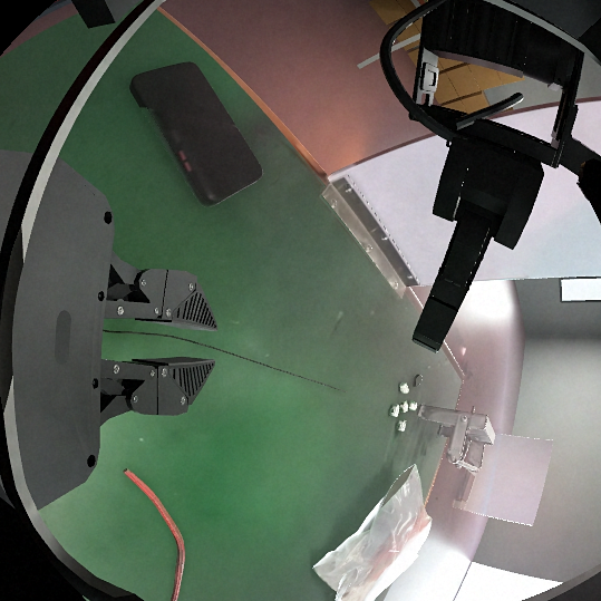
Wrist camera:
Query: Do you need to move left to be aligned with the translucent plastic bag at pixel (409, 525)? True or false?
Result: false
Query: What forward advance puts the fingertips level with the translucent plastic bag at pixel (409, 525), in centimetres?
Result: 19.9 centimetres forward.
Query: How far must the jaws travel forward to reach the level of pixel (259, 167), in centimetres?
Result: About 5.8 centimetres along the axis.
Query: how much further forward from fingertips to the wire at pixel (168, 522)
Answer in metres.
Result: 0.018 metres from the fingertips.
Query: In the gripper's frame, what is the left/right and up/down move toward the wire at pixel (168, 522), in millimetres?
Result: It's 54 millimetres left and 164 millimetres down in the gripper's frame.
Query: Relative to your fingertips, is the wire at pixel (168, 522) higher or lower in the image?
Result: The wire at pixel (168, 522) is lower in the image.
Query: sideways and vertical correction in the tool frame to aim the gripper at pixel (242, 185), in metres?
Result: To center pixel (242, 185) on the tool axis, the gripper moves 0.010 metres right and 0.153 metres up.
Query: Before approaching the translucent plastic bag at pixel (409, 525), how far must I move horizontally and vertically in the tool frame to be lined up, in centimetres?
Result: You'd move 22.0 centimetres right and 28.0 centimetres down.
